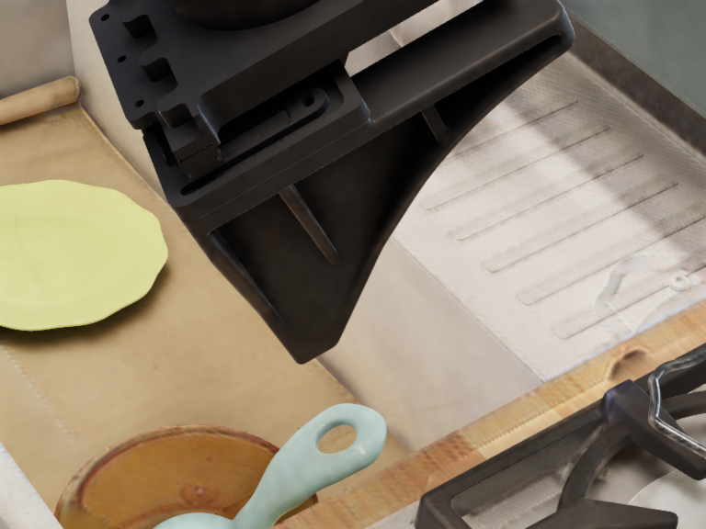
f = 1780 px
So how far away from us is the silver metal pot located at (666, 366) in this picture? Reply in plain English. Answer: Estimated at 48.0 cm.
How far does the teal brush located at (289, 469) lie from the point of view of this shot? Reply in plain English. Answer: 57.6 cm.
Depth of the yellow green plate located at (81, 229) from the viewer? Reply in plain English. Answer: 73.4 cm, roughly.
Point (681, 91) is how far from the camera? Reply in plain English. Answer: Looks like 57.6 cm.
What depth would a depth sensor at the camera report for point (634, 412)? Reply in plain English. Answer: Around 50.0 cm.
If I'm looking through this camera, how far away is point (33, 343)? Reply in plain English. Answer: Depth: 68.7 cm.
